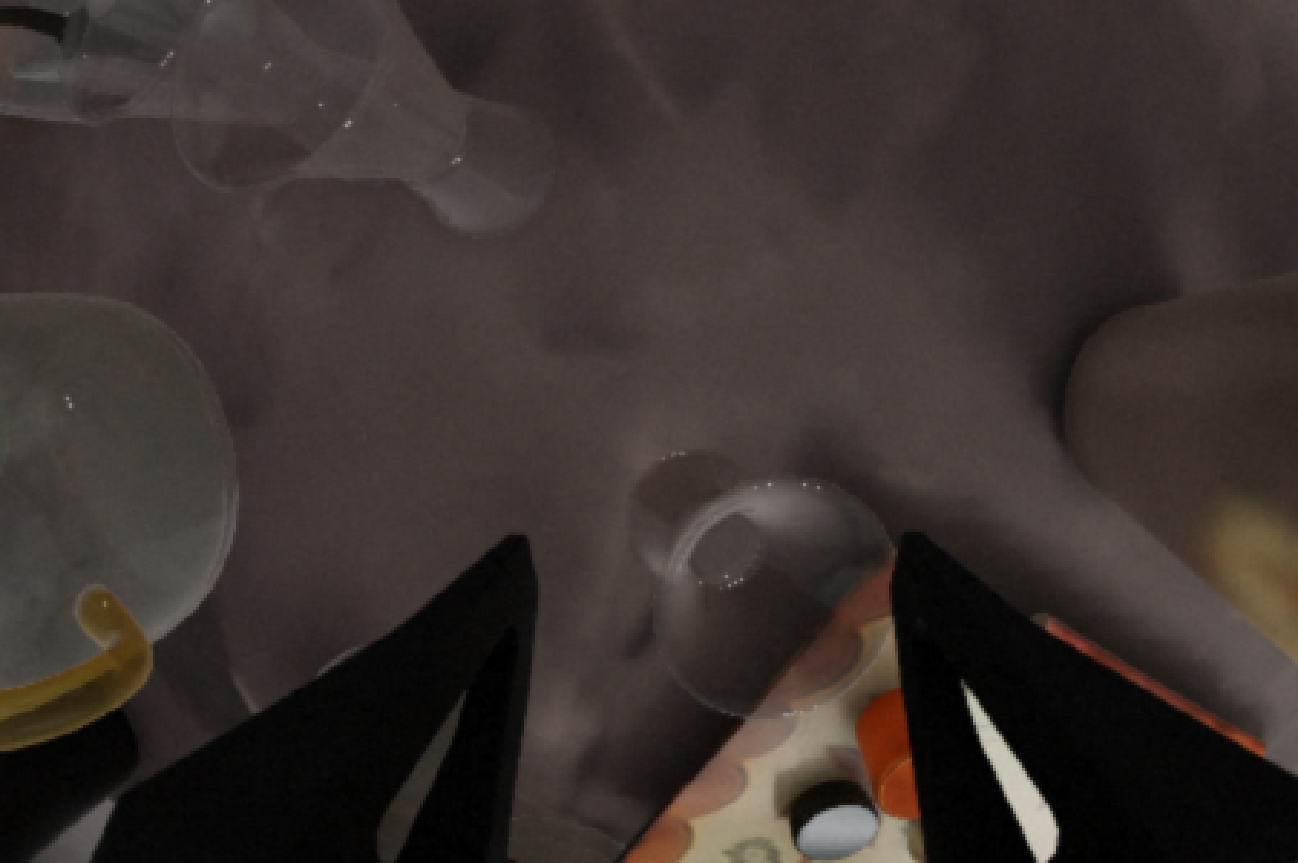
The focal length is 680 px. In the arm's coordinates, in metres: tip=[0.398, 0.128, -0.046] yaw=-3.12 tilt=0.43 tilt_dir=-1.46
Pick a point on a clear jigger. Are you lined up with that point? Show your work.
Clear jigger: pixel (772, 582)
Spot straight below the gripper: (718, 517)
Error right in the picture: about 0.012 m
Error up in the picture: about -0.017 m
Picture right, in the arm's axes = (cos(yaw), sin(yaw)) = (cos(-3.12), sin(-3.12)) = (-1.000, -0.022)
Picture up, in the arm's axes = (-sin(yaw), cos(yaw)) = (0.022, -1.000)
Move = error right * picture right + error up * picture up = 0.012 * (-1.000, -0.022) + (-0.017) * (0.022, -1.000) = (-0.012, 0.017) m
Target = tip + move = (0.398, 0.128) + (-0.012, 0.017) = (0.386, 0.145) m
Length of the move = sqrt((-0.012)^2 + 0.017^2) = 0.021 m
Lined up (within 0.02 m)? 0.021 >= 0.02, so no
